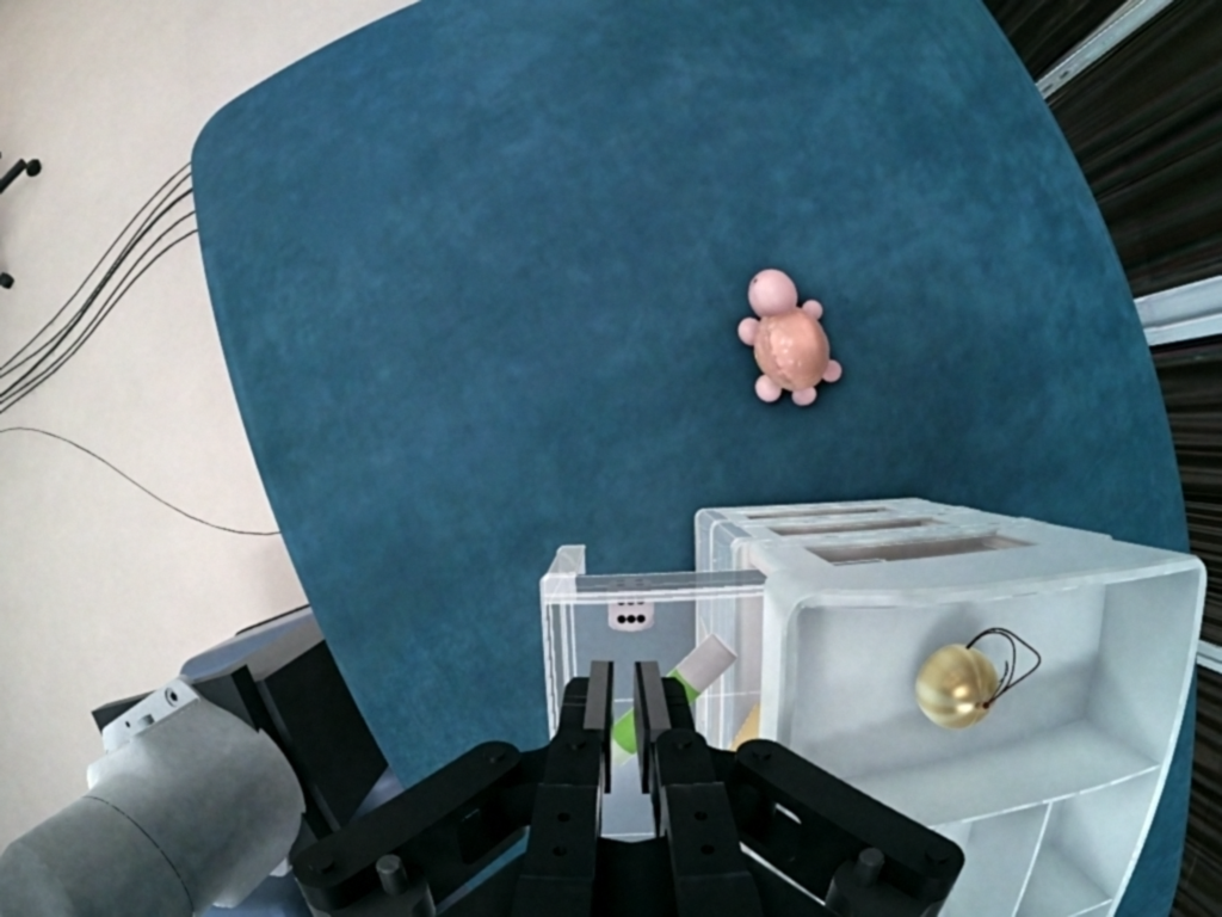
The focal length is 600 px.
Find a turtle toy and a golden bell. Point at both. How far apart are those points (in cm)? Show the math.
Turtle toy: pixel (806, 351), depth ~ 34.3 cm
Golden bell: pixel (961, 689), depth ~ 16.0 cm
Offset in the image plane ~ 13.8 cm
Depth offset = 34.3 - 16.0 = 18.3 cm
Straight-line distance = sqrt(offset in the image plane**2 + depth offset**2) = sqrt(13.8**2 + 18.3**2) = 22.9 cm
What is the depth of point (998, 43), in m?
0.37
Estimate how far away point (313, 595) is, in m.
0.38
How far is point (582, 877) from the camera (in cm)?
8.3
